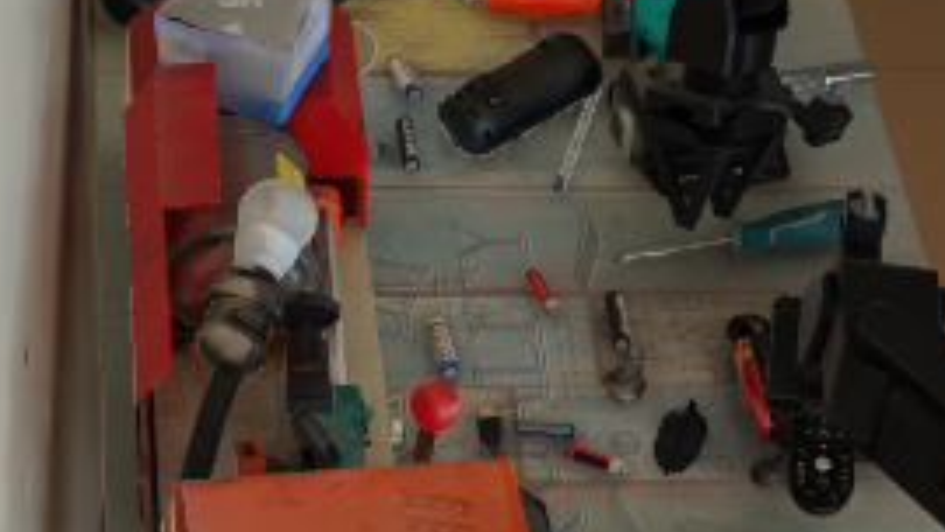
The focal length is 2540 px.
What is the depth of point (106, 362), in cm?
180.8
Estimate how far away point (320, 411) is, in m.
1.66
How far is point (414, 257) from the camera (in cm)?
191.1
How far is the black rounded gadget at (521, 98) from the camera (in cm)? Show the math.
Real size ≈ 5.9 cm
Edges: (501, 63), (538, 127)
Size in the image = √((538 - 501)² + (127 - 63)²) = 74 px
Distance from the camera = focal length × real size / size in the image = 2540 × 5.9 / 74 = 202.5 cm
